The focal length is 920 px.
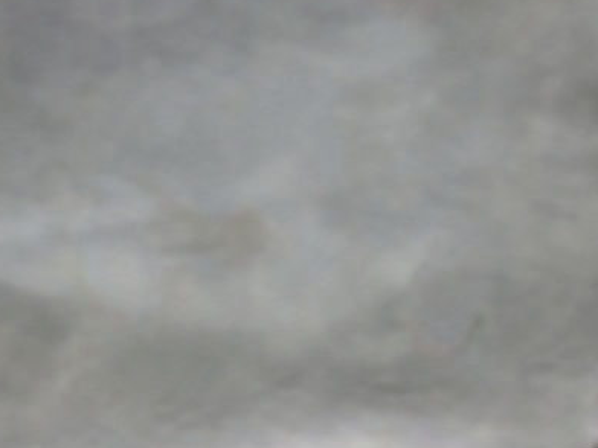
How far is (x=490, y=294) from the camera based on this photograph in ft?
0.802

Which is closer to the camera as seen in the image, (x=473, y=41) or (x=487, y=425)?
(x=473, y=41)

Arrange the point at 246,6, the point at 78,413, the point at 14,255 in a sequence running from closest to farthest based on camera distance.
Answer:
the point at 246,6, the point at 14,255, the point at 78,413

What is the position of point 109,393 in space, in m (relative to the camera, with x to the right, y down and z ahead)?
(-0.053, 0.047, 0.255)

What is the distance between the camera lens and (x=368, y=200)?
0.763ft

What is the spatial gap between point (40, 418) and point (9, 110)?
0.089 metres

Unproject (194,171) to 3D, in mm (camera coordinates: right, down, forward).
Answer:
(-26, -13, 228)

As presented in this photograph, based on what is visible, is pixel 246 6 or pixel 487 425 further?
pixel 487 425

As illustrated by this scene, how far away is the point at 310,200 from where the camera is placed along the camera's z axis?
232 mm

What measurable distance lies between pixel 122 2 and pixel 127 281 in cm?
7.2

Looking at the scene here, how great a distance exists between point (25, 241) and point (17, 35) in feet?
0.172

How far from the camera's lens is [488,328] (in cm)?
24.9

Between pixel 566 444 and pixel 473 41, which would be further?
pixel 566 444

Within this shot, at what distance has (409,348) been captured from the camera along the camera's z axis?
250 mm

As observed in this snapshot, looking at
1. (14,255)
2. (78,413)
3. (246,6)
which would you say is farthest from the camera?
(78,413)

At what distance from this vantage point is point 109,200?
23.1cm

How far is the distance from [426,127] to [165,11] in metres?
0.068

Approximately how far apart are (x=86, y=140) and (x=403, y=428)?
0.119 meters

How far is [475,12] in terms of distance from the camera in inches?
8.41

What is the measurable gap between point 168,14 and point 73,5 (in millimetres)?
21

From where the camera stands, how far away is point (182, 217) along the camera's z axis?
23.3 cm

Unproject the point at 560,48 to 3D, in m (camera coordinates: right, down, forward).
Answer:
(0.062, -0.042, 0.218)

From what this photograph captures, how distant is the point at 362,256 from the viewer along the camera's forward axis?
239mm
